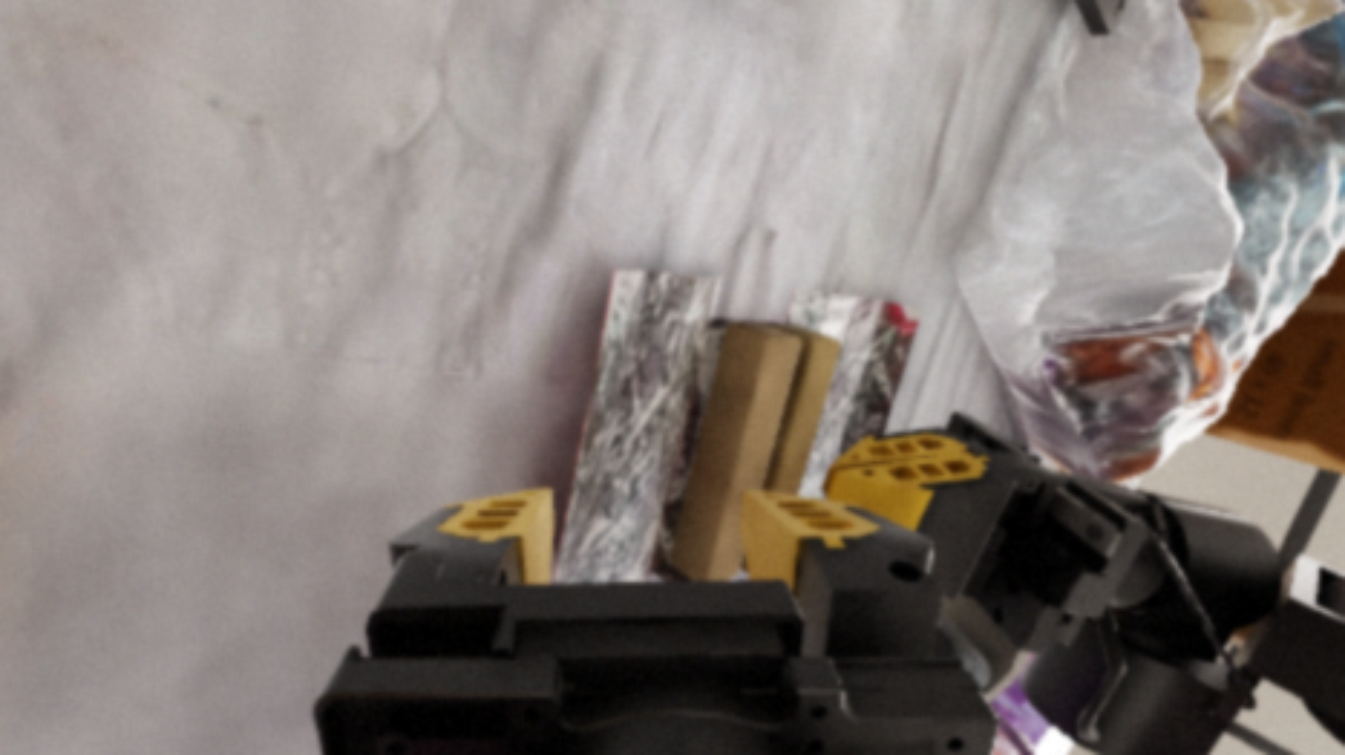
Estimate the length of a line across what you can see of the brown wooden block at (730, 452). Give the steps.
Actual size ≈ 3.2 cm
Edges: (697, 444), (768, 462)
Size in the image = √((768 - 697)² + (462 - 444)²) = 73 px
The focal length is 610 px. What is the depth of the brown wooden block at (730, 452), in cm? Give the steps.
Depth = focal length × actual size / size in the image = 610 × 3.2 / 73 = 26.7 cm
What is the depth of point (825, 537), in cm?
12.3
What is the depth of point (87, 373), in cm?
13.4
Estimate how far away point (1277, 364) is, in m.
0.80
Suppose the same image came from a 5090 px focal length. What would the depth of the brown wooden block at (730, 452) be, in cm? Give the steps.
Depth = focal length × actual size / size in the image = 5090 × 3.2 / 73 = 223.1 cm
